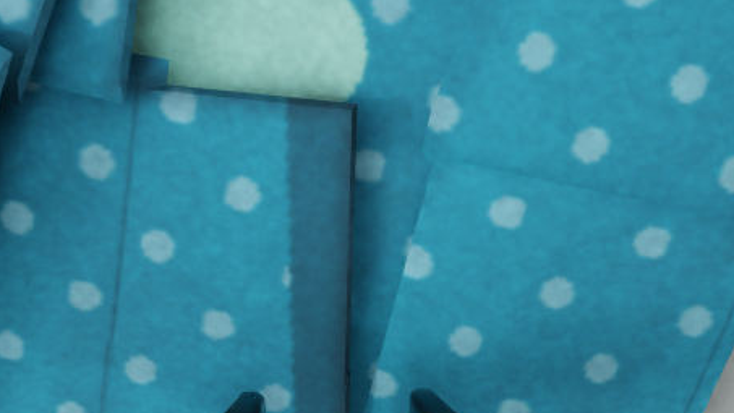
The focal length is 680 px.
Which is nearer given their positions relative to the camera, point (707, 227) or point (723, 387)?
point (707, 227)

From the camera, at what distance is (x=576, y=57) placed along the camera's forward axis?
0.516 ft

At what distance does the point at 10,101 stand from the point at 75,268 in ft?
0.145

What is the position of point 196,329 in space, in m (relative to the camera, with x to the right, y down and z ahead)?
(-0.044, 0.032, 0.173)

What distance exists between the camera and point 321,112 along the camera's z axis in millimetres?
155

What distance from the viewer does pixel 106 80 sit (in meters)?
0.148

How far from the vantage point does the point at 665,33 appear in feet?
0.515

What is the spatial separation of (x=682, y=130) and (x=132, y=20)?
0.128m

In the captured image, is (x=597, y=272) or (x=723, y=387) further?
(x=723, y=387)

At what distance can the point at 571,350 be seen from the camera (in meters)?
0.178

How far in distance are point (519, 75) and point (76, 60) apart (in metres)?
0.100

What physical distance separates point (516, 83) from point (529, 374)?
0.076 m

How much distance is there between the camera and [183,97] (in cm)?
15.3

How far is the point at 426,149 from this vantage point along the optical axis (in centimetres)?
16.3

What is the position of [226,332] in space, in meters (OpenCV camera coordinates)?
(-0.036, 0.032, 0.173)

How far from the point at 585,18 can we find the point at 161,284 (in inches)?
4.68

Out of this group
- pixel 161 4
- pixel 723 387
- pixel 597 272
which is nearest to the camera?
pixel 161 4

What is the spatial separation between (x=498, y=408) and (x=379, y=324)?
0.039 m

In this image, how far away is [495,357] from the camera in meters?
0.178

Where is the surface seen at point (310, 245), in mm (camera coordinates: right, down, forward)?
(-14, 9, 165)

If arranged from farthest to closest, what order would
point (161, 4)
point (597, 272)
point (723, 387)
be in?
point (723, 387)
point (597, 272)
point (161, 4)

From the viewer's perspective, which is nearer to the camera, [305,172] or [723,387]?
[305,172]

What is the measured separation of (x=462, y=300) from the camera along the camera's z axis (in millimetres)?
172
